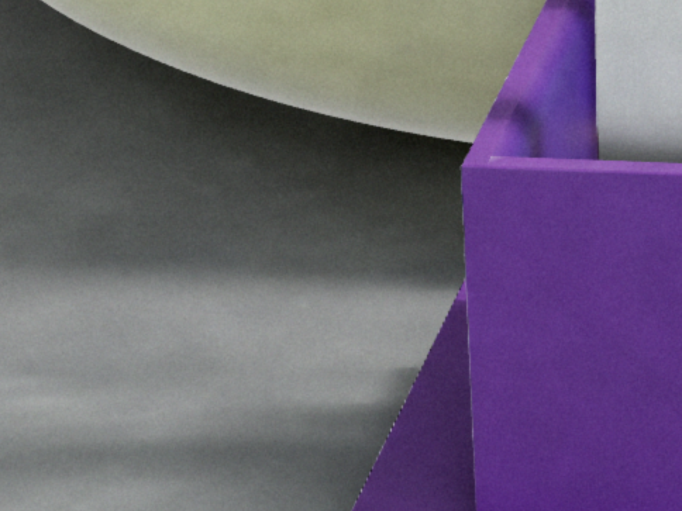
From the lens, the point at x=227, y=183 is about 638 millimetres away.
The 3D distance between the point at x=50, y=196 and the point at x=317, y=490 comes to 89 millimetres.
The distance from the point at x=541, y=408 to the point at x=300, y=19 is 108 millimetres.
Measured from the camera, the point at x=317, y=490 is 561 millimetres away.
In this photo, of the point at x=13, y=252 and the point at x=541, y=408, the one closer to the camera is the point at x=541, y=408.
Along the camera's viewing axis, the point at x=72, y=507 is 560 millimetres out.
